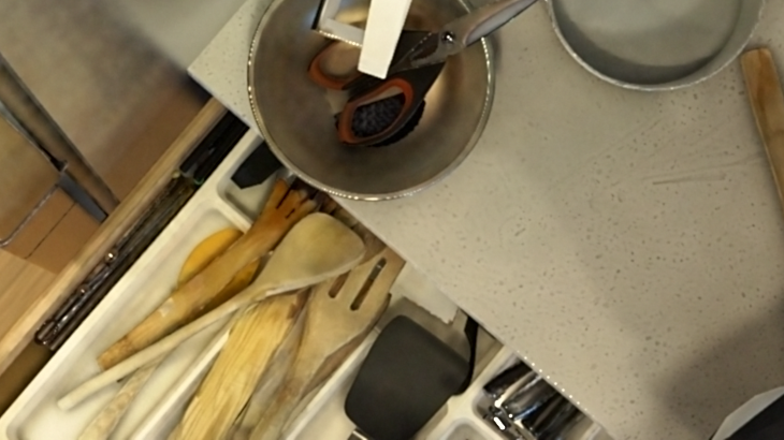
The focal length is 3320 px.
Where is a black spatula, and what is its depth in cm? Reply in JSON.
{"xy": [415, 377], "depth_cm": 278.8}
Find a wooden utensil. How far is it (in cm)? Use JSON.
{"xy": [780, 125], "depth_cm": 268.6}
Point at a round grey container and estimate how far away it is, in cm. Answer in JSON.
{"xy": [643, 18], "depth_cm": 270.6}
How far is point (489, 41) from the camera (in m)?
2.642
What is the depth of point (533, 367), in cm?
268.9
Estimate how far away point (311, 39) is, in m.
2.716
